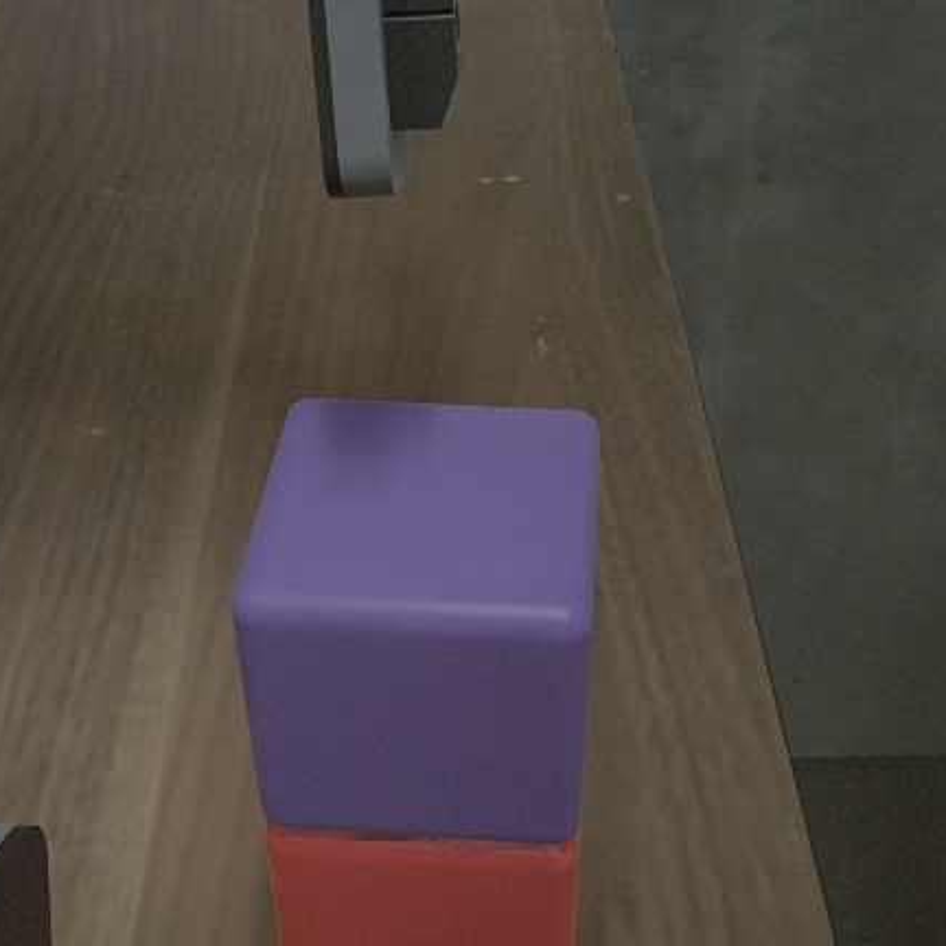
1. How far to go forward till I'm level with the spot at pixel (114, 771)?
Options: 10.6 centimetres | 7.4 centimetres | 5.2 centimetres
10.6 centimetres
2. Do I correct left or right to get aligned with the spot at pixel (114, 771)?
Options: right | left
left
3. teleop check: sideways distance from claw to the spot at pixel (112, 60)?
Options: right: 12.6 centimetres | left: 12.6 centimetres
left: 12.6 centimetres
